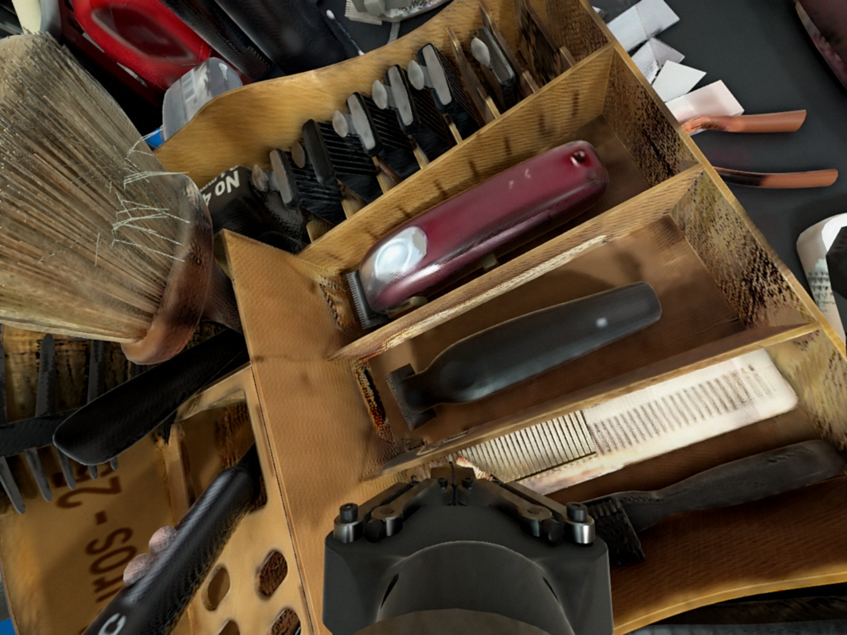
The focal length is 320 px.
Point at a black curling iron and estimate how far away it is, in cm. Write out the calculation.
Pixel: (172, 556)
Edges: (157, 530), (213, 567)
Apparent size = √((213 − 157)² + (567 − 530)²) = 67 px
Physical size ≈ 2.5 cm
Depth = focal length × physical size / apparent size = 320 × 2.5 / 67 = 11.9 cm
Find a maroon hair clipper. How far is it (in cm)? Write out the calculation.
Pixel: (421, 262)
Edges: (353, 296), (602, 162)
Apparent size = √((602 − 353)² + (296 − 162)²) = 283 px
Physical size ≈ 17.5 cm
Depth = focal length × physical size / apparent size = 320 × 17.5 / 283 = 19.8 cm
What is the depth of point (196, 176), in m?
0.234
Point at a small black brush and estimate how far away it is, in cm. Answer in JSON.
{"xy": [748, 486], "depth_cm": 15.4}
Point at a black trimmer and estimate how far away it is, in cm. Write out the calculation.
Pixel: (476, 378)
Edges: (396, 402), (654, 290)
Apparent size = √((654 − 396)² + (402 − 290)²) = 281 px
Physical size ≈ 15.3 cm
Depth = focal length × physical size / apparent size = 320 × 15.3 / 281 = 17.4 cm
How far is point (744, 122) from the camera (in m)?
0.174
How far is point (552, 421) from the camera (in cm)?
20.2
